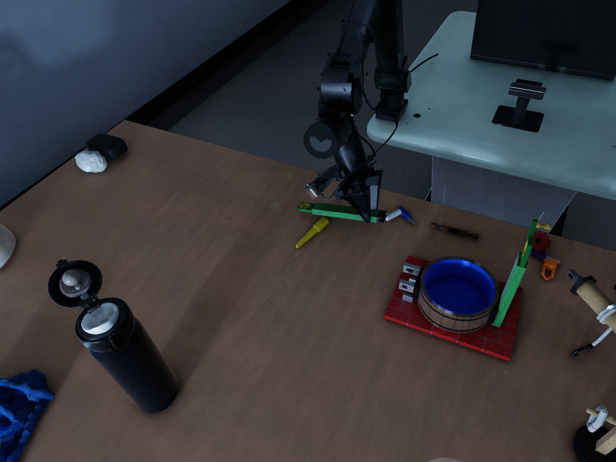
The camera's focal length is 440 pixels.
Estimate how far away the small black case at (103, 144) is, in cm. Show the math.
True size ≈ 9.6 cm
Endpoints: (90, 138), (123, 153)
Apparent size = √((123 - 90)² + (153 - 138)²) = 36 px
Distance from the camera = focal length · true size / apparent size = 440 · 9.6 / 36 = 117.3 cm
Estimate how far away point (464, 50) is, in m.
1.355
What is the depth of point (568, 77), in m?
1.203
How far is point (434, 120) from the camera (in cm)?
111.7
